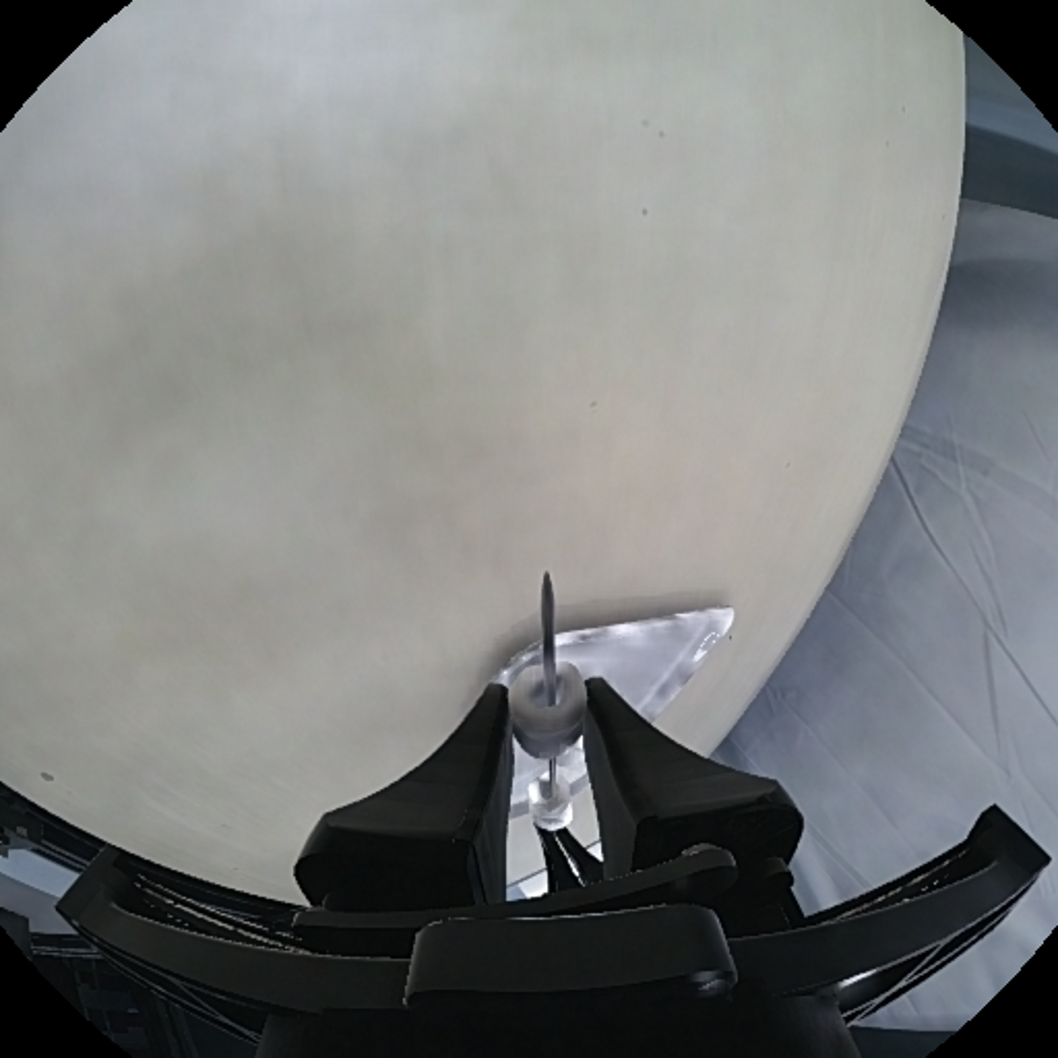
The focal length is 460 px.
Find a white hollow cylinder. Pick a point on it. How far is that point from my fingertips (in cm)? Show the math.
Where the fingertips would meet: pixel (546, 709), depth ≈ 11.3 cm
White hollow cylinder: pixel (558, 720), depth ≈ 9.2 cm
Forward = object depth - fingertip depth = 9.2 - 11.3 = -2.1 cm
Right of the fingertips ≈ 0.2 cm
Down from the fingertips ≈ -0.6 cm
Straight-line distance = √(forward² + right² + down²) = √((-2.1)² + 0.2² + (-0.6)²) = 2.2 cm
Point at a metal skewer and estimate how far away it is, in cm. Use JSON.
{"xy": [546, 620], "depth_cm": 8.0}
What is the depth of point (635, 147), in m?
0.092
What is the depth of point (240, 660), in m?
0.132
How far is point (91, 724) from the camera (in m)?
0.109
